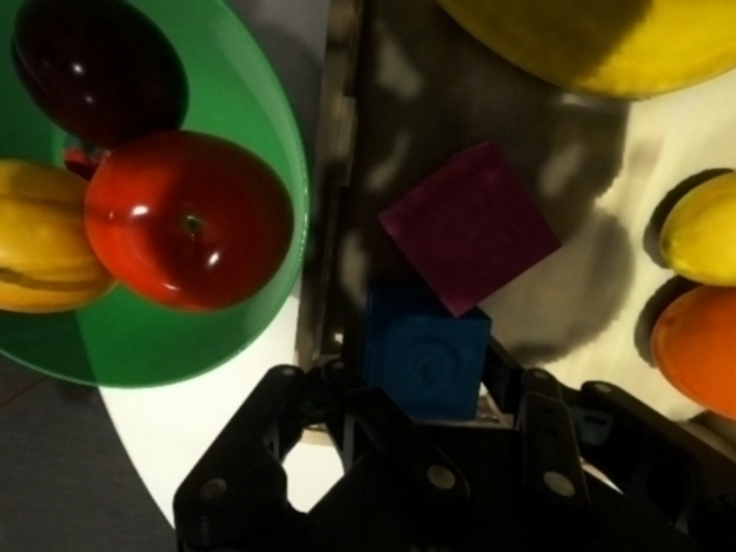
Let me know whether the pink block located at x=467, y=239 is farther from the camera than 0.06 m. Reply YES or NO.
YES
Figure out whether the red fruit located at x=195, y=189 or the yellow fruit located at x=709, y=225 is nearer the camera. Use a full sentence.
From the camera's viewpoint, the closer of the yellow fruit located at x=709, y=225 and the red fruit located at x=195, y=189 is the red fruit.
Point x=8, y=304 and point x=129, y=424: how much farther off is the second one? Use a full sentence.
Behind point x=8, y=304, at a greater camera distance, sits point x=129, y=424, by 0.116 m.
